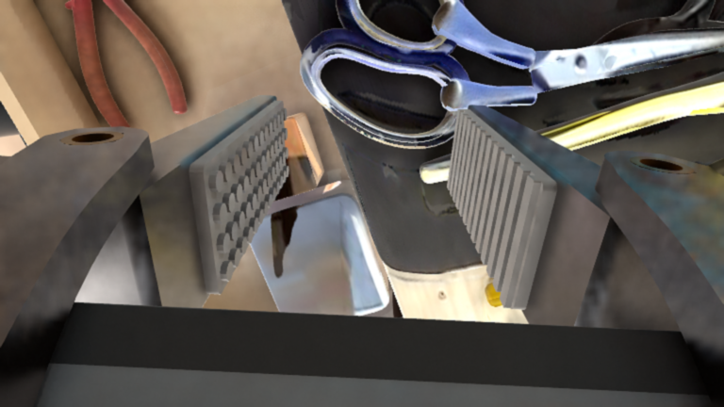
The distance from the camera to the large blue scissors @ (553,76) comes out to 16.2 cm.
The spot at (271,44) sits 25.0 cm from the camera.
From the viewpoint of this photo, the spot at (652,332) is 2.6 cm away.
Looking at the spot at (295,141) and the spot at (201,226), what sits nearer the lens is the spot at (201,226).
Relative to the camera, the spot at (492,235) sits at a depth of 7.1 cm.
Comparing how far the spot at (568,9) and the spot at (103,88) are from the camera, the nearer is the spot at (568,9).
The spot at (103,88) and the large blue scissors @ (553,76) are 25.9 cm apart.
